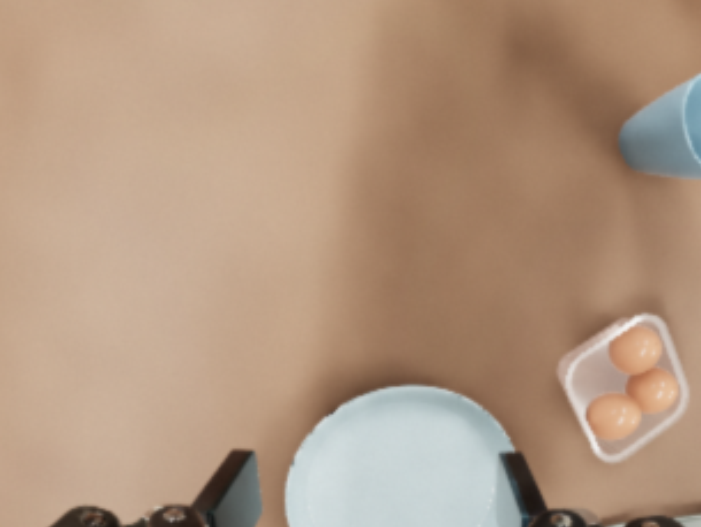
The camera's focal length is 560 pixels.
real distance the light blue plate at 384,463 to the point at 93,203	30.4 cm
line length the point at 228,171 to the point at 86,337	17.1 cm
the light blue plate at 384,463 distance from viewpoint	41.9 cm
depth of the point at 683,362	44.7 cm
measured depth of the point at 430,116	42.0 cm
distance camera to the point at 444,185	42.3 cm
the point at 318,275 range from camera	41.9 cm
